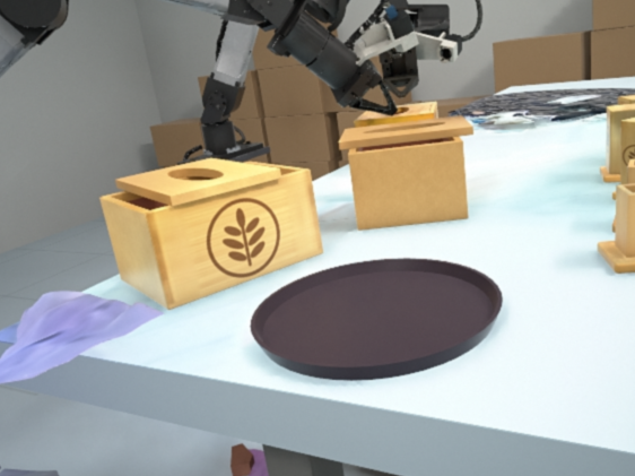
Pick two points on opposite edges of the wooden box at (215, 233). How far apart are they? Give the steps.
Actual span ≈ 19.2 cm
Edges: (115, 257), (316, 210)
Apparent span = √((316 − 115)² + (257 − 210)²) = 206 px
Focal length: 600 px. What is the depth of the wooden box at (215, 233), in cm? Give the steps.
Distance = focal length × actual span / apparent span = 600 × 19.2 / 206 = 55.9 cm
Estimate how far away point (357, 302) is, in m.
0.458
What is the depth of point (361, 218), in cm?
64.1
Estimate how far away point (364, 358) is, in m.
0.374
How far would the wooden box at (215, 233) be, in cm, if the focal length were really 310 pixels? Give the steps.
Distance = focal length × actual span / apparent span = 310 × 19.2 / 206 = 28.9 cm
